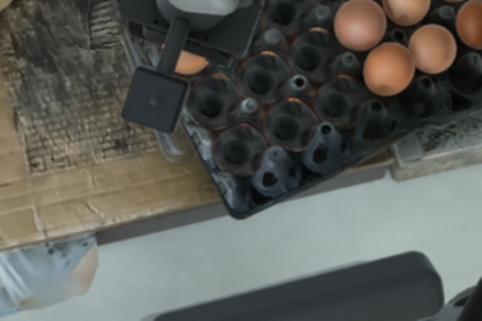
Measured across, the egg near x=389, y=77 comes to four centimetres.
